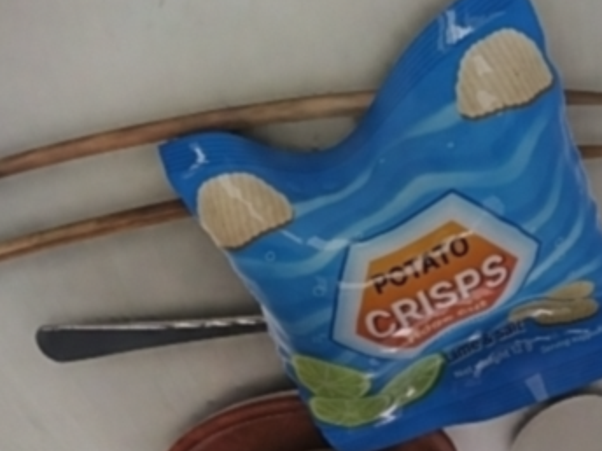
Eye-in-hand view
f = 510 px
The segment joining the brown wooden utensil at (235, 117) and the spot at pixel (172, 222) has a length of 4.3 centimetres.
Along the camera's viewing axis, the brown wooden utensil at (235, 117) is 14.0 centimetres out.
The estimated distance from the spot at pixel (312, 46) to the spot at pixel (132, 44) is 5.0 centimetres.
